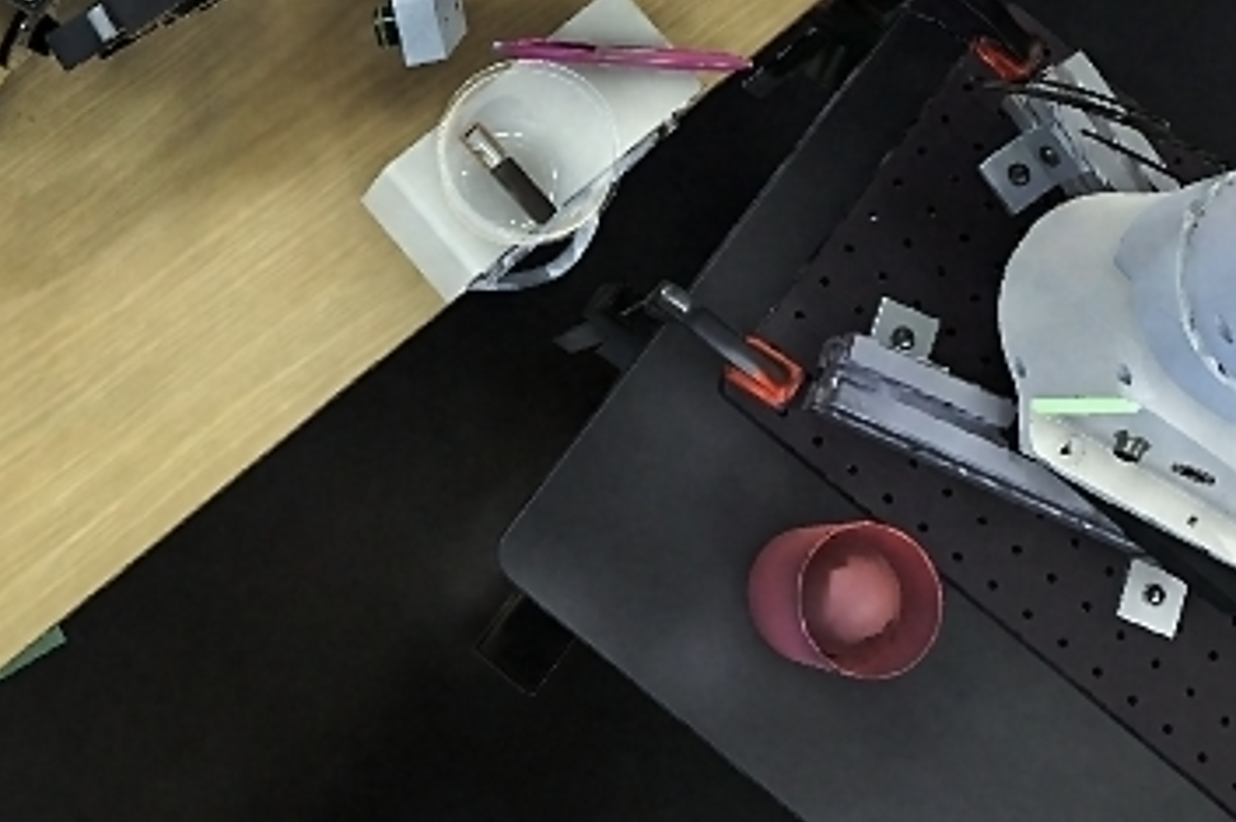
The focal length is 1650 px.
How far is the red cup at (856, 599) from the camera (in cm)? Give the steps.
Real size ≈ 10.1 cm
Edge pixels: (749, 599), (941, 599)
Size in pixels = 941 - 749 = 192 px
Distance from the camera = focal length × real size / size in pixels = 1650 × 10.1 / 192 = 86.8 cm
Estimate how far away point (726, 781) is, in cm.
162.5
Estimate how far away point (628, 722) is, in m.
1.623
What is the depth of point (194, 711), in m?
1.569
